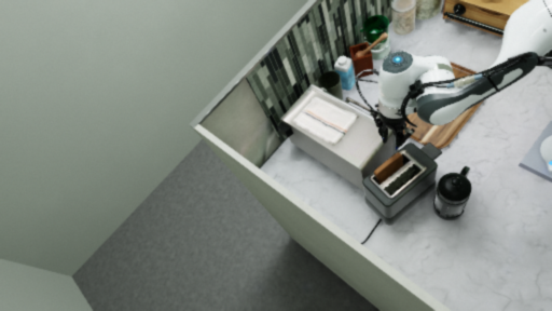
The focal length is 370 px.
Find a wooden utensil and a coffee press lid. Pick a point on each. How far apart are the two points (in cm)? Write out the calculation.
Wooden utensil: pixel (362, 54), depth ≈ 160.0 cm
Coffee press lid: pixel (460, 188), depth ≈ 114.7 cm
Offset across the image ≈ 57.1 cm
Depth offset = 160.0 - 114.7 = 45.3 cm
Total distance = sqrt(offset across the image^2 + depth offset^2) = sqrt(57.1^2 + 45.3^2) = 72.9 cm
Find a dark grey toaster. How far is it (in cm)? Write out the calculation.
Location: (406, 179)
Edge pixels: (371, 208), (440, 150)
Apparent span = sqrt((440 - 371)^2 + (208 - 150)^2) = 90 px
Physical span ≈ 31.1 cm
Distance = focal length * physical span / apparent span = 370 * 31.1 / 90 = 127.9 cm
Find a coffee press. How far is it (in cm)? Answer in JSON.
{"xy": [445, 208], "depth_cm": 122.8}
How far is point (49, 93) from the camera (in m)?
1.92
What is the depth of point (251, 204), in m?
2.53
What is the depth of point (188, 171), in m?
2.82
